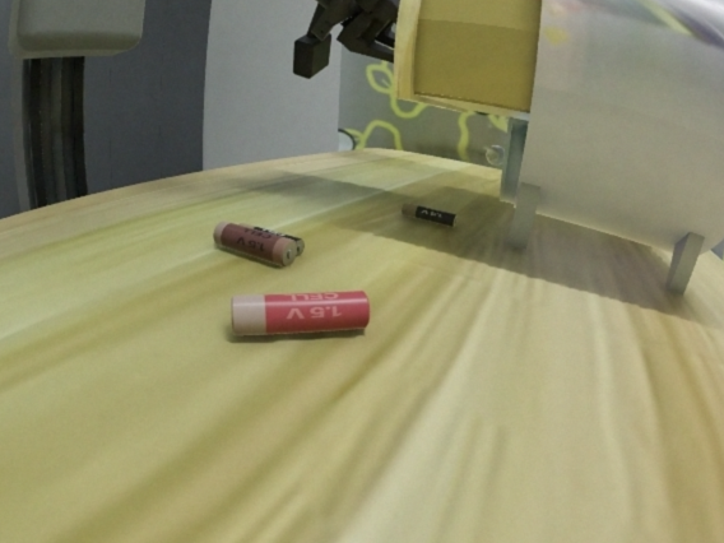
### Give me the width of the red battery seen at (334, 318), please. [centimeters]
about 1.4cm

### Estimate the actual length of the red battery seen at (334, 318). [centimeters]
about 4.9cm

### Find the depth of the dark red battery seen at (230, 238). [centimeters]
about 19.5cm

